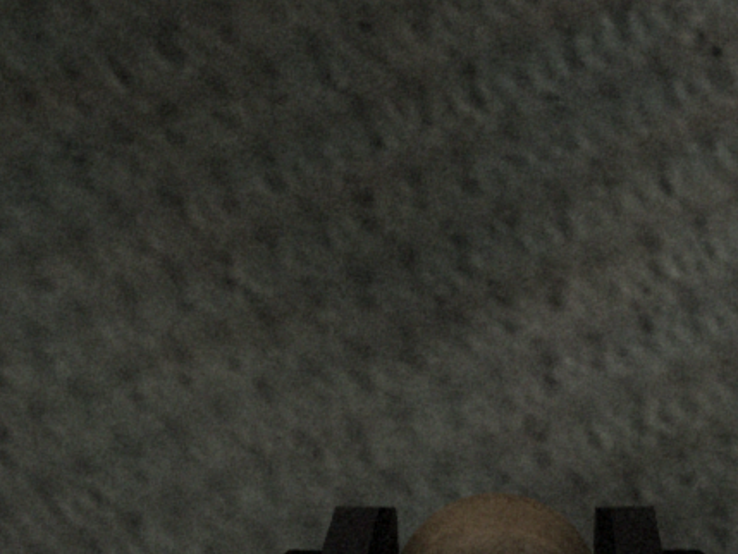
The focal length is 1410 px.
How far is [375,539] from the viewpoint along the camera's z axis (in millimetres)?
156

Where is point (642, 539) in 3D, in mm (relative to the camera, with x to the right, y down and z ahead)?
(30, 29, 153)

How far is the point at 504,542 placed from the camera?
0.522 ft

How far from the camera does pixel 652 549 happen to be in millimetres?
151

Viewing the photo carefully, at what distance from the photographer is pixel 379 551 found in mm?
154

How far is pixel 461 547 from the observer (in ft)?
0.525

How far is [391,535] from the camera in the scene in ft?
0.530

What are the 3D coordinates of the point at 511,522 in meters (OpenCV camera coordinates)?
(0.016, 0.028, 0.161)

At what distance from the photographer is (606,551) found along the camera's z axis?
151mm

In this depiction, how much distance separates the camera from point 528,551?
0.522 feet

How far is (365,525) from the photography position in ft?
0.523

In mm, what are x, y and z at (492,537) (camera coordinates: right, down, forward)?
(14, 29, 159)
